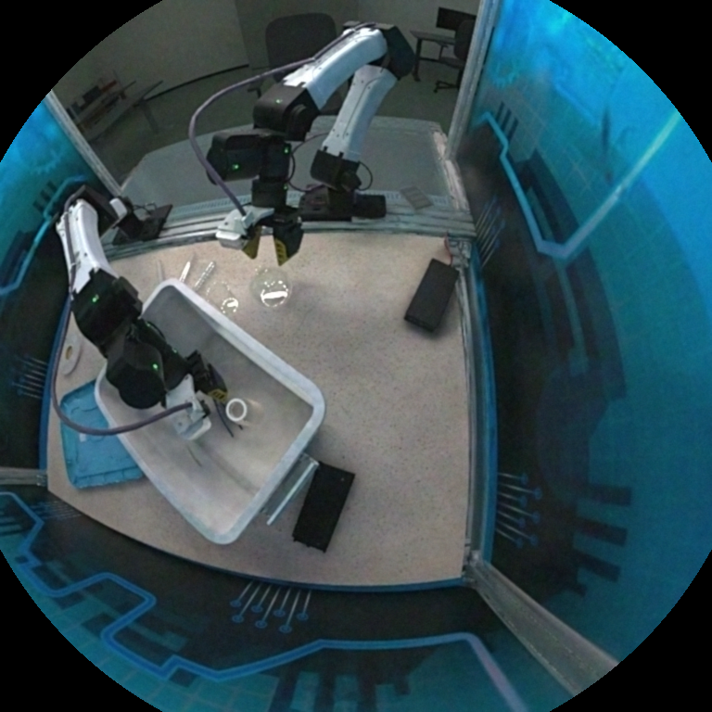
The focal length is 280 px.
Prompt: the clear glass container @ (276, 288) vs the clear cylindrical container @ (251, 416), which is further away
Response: The clear glass container

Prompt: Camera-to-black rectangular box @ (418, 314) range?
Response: About 484mm

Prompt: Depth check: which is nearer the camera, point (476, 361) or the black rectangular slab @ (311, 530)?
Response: The black rectangular slab @ (311, 530)

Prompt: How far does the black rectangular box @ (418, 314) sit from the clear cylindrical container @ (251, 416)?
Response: About 330mm

